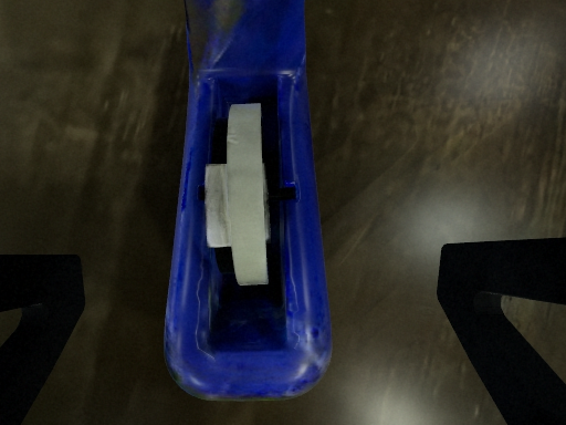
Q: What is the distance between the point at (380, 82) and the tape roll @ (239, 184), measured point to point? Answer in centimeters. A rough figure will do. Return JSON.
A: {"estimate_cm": 17}
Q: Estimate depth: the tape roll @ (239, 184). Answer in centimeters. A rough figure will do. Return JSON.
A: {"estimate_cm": 12}
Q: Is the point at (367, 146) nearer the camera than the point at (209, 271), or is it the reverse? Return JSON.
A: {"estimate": "point at (209, 271)"}
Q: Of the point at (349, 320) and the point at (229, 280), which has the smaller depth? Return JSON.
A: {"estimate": "point at (229, 280)"}
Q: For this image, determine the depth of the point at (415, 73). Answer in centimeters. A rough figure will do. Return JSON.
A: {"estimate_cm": 25}
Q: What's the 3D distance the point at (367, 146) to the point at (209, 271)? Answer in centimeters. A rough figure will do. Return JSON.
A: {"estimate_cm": 15}
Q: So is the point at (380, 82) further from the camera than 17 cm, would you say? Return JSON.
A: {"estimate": true}
